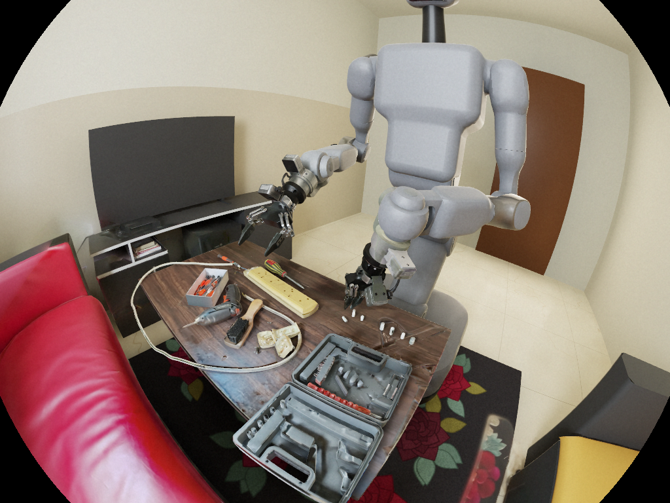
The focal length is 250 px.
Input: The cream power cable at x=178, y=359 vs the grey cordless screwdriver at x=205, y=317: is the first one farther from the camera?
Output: nope
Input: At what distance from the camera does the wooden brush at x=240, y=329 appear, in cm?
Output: Depth: 55.3 centimetres.
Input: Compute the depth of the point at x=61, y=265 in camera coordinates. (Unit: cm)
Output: Roughly 52.7 centimetres from the viewpoint.
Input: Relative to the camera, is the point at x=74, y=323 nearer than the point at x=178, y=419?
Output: yep
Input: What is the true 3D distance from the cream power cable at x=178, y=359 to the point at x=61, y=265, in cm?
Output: It comes to 68.1 centimetres.
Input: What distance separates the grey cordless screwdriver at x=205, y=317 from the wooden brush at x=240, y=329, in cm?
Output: I'd say 10.3 centimetres.
